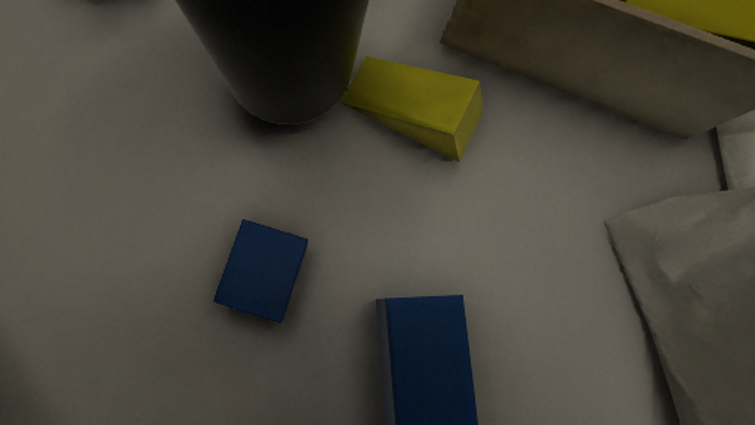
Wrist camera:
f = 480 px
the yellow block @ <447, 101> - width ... 3.1 centimeters.
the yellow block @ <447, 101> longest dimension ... 6.3 centimeters.
